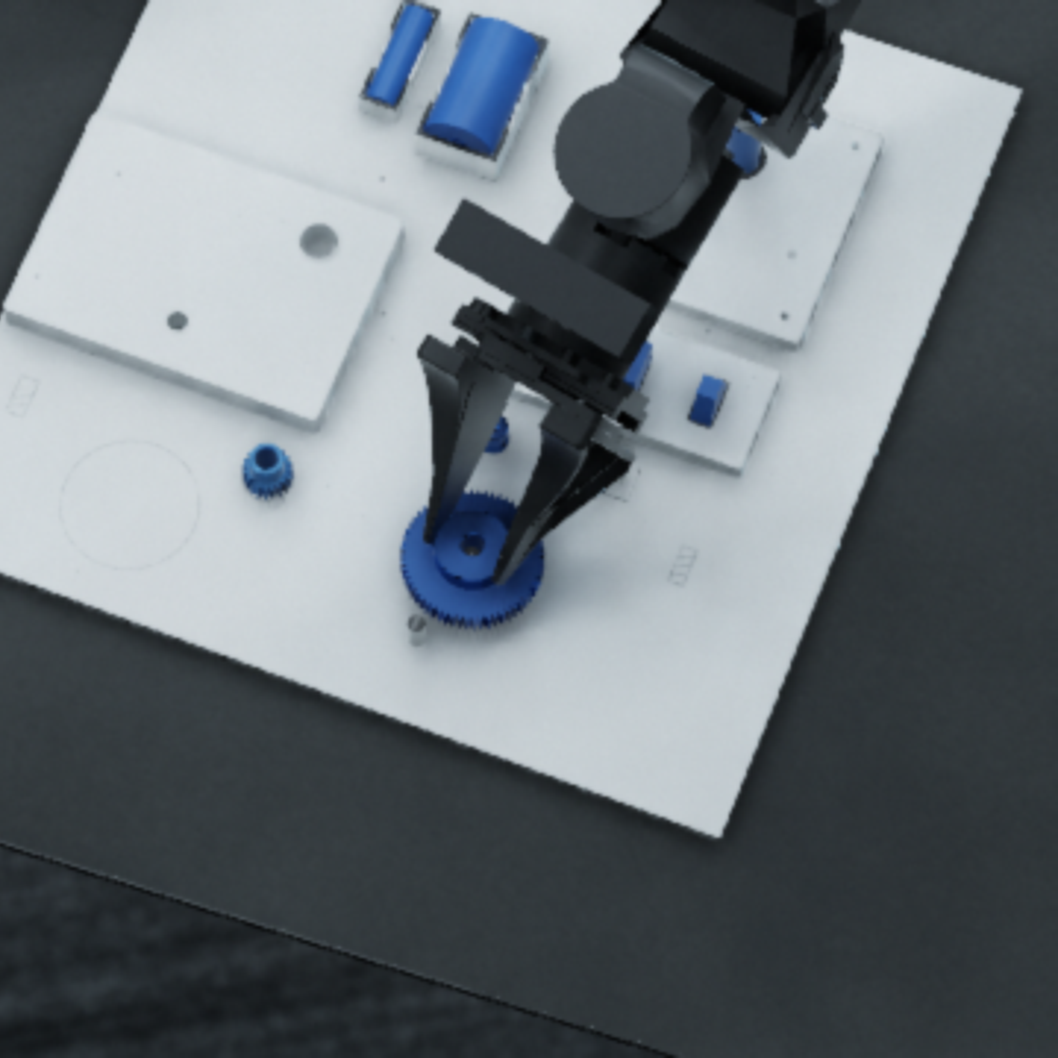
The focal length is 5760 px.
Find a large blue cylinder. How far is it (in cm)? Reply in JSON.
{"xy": [456, 110], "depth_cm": 256.2}
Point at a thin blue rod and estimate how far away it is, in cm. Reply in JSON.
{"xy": [412, 22], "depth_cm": 260.1}
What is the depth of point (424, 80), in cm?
260.5
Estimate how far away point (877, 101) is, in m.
2.587
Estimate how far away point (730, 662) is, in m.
2.486
